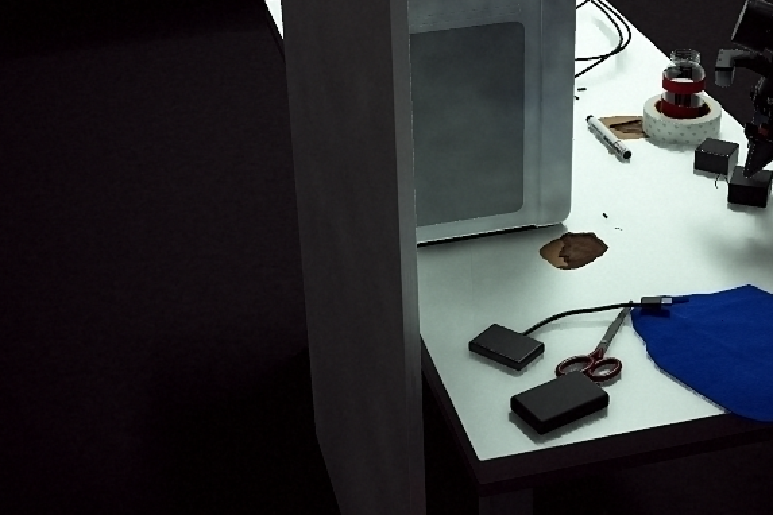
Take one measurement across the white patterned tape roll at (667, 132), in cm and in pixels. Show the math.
Physical span ≈ 11.2 cm
Edges: (643, 117), (720, 122)
Span in pixels = √((720 - 643)² + (122 - 117)²) = 77 px
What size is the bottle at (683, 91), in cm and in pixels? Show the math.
Physical span ≈ 10.3 cm
Edges: (683, 48), (683, 118)
Span in pixels = 118 - 48 = 70 px
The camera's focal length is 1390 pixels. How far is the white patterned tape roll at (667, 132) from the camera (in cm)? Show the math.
Depth = focal length × physical span / span in pixels = 1390 × 11.2 / 77 = 202.2 cm
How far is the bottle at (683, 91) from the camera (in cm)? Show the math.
Depth = focal length × physical span / span in pixels = 1390 × 10.3 / 70 = 204.5 cm
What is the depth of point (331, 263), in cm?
212.0
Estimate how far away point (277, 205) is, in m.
3.468
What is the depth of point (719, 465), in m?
2.553
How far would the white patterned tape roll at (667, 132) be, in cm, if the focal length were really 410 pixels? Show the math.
Depth = focal length × physical span / span in pixels = 410 × 11.2 / 77 = 59.6 cm
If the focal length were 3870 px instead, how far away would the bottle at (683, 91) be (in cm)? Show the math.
Depth = focal length × physical span / span in pixels = 3870 × 10.3 / 70 = 569.4 cm
